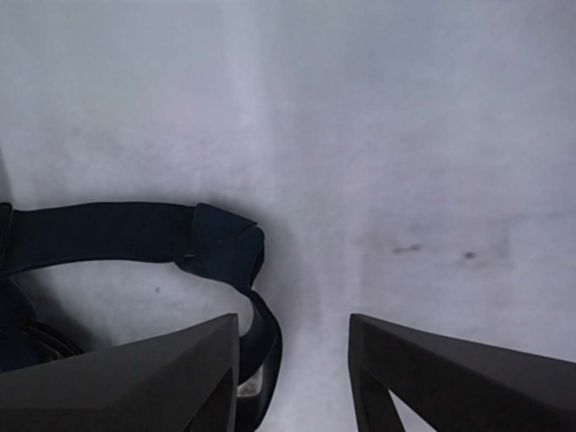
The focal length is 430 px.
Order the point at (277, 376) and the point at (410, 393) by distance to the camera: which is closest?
The point at (410, 393)
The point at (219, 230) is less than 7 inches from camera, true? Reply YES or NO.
YES
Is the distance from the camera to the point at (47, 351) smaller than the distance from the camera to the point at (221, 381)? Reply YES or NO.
NO
